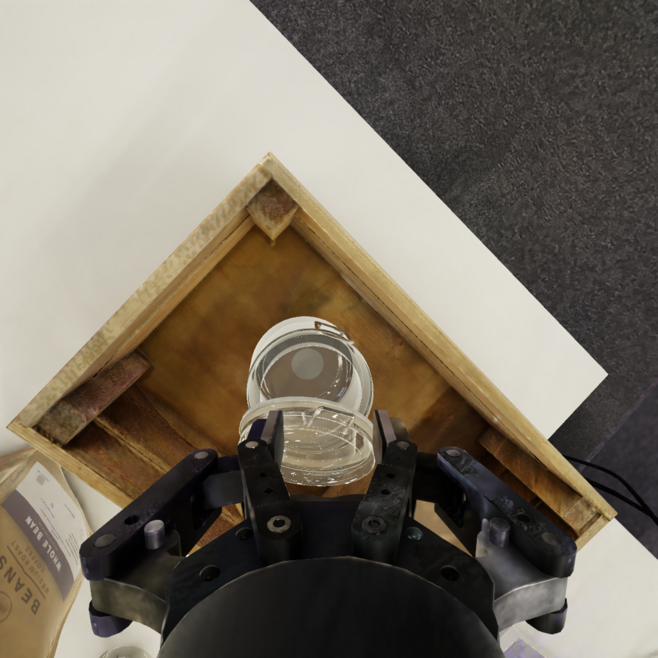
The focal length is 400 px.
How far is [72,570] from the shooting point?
332 millimetres

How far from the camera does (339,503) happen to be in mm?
131

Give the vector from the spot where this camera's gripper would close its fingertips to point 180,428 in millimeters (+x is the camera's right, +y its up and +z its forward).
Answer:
(-133, -40, 152)

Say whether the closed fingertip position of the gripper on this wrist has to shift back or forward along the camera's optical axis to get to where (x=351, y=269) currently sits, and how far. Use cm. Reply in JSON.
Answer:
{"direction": "forward", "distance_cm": 7.5}

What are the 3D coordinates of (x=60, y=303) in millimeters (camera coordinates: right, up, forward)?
(-235, 22, 353)

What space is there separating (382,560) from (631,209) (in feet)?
4.824

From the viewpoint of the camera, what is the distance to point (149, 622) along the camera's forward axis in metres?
0.104

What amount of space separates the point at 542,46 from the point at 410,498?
4.446ft

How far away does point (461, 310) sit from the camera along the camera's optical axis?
40.4cm

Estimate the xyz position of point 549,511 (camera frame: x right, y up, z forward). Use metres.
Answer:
(0.182, -0.151, 0.333)

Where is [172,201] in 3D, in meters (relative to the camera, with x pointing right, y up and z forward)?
(-0.136, 0.111, 0.350)

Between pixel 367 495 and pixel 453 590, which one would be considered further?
pixel 367 495

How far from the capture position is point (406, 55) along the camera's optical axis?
1.037m

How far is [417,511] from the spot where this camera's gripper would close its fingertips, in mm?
146

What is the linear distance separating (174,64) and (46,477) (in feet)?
1.208

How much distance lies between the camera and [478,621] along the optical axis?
75 mm

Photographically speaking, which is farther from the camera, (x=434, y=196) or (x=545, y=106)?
(x=545, y=106)

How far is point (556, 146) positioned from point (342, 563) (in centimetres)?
135.7

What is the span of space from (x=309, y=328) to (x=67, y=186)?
238mm

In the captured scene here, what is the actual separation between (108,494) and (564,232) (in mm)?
1308

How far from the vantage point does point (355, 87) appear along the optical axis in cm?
103.4

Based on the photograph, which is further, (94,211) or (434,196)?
(434,196)

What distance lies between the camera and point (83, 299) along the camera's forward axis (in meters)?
0.354

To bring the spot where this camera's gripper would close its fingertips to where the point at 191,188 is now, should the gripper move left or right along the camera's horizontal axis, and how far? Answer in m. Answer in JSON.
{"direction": "left", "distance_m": 0.119}

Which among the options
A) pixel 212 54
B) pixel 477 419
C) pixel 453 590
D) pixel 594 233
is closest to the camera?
pixel 453 590

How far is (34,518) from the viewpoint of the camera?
1.019ft

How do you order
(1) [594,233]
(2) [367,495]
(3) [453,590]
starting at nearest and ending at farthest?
(3) [453,590] → (2) [367,495] → (1) [594,233]
